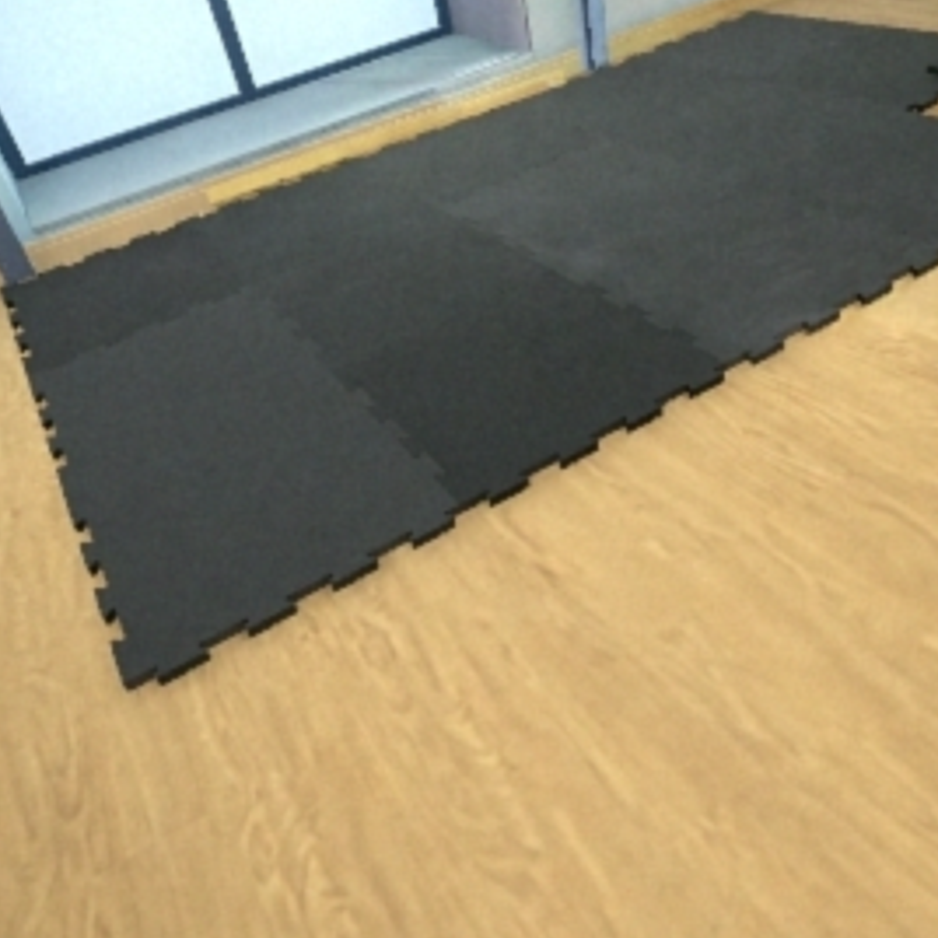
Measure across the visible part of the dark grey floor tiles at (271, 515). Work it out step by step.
Real size ≈ 48.0 cm
Edges: (94, 598), (409, 452)
Size in the image = √((409 − 94)² + (598 − 452)²) = 347 px
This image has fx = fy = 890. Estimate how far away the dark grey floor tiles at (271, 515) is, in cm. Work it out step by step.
Distance = focal length × real size / size in the image = 890 × 48.0 / 347 = 123.1 cm
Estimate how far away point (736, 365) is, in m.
1.37
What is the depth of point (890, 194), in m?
1.68
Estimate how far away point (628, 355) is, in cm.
142.4
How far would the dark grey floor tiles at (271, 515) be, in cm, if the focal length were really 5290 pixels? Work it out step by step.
Distance = focal length × real size / size in the image = 5290 × 48.0 / 347 = 731.8 cm
